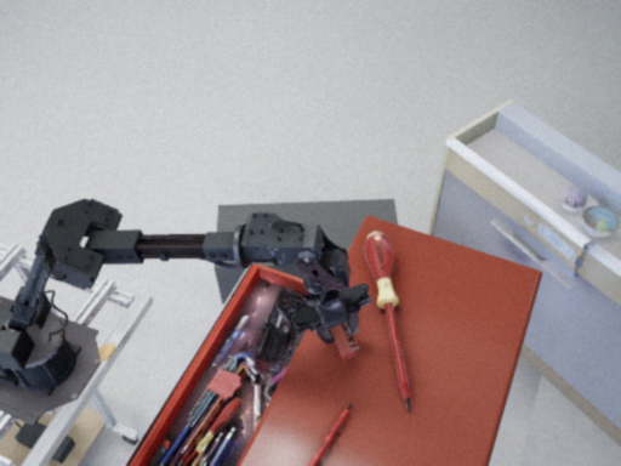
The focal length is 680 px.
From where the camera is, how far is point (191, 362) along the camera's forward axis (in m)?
1.054

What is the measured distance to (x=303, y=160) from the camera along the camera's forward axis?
2.513m

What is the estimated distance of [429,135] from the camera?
2593mm

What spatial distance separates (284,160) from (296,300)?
1417mm

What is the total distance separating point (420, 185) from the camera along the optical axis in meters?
2.428

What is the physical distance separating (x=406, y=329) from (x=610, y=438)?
1.236 meters

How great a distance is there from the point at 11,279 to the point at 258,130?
103.7 centimetres

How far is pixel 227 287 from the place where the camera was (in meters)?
1.663

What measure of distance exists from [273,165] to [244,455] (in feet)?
5.877

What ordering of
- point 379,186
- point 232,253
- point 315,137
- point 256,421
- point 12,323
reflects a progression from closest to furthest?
1. point 232,253
2. point 12,323
3. point 256,421
4. point 379,186
5. point 315,137

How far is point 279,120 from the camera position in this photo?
2.657 m

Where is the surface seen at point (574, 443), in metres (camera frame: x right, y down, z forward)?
(0.707, 0.564, 1.817)

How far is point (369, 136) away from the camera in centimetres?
259.3

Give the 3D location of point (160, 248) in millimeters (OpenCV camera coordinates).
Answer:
(-166, 17, 752)

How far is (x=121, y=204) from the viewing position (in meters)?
2.386

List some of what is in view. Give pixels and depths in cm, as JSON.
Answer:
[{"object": "pale purple rounded toy", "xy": [575, 203], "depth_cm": 163.4}, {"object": "open tool drawer", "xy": [140, 456], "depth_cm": 95.9}, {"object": "red bit holder", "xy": [339, 341], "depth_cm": 84.0}]

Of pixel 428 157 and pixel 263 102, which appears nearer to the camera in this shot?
pixel 428 157

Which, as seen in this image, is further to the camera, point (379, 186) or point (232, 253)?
point (379, 186)
